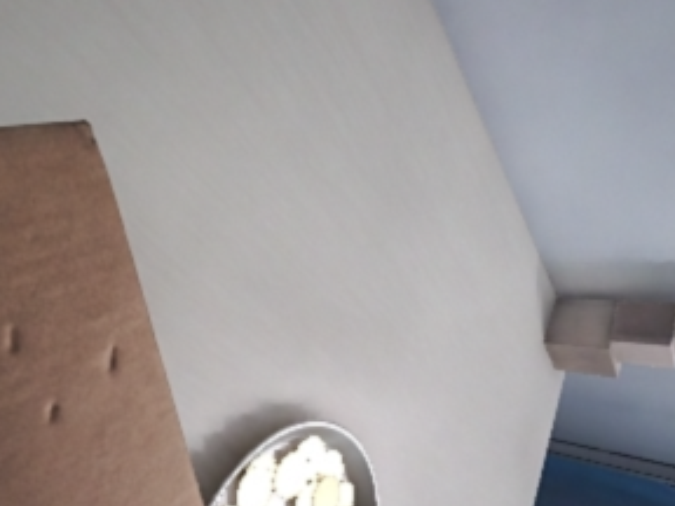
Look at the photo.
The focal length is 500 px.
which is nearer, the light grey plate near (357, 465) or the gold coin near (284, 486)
the gold coin
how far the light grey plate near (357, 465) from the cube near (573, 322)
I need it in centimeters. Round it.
about 49 cm
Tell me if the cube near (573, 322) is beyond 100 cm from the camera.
no
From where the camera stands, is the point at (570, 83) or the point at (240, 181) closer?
the point at (240, 181)
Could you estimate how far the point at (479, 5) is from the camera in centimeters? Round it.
about 50 cm
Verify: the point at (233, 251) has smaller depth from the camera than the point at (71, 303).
no
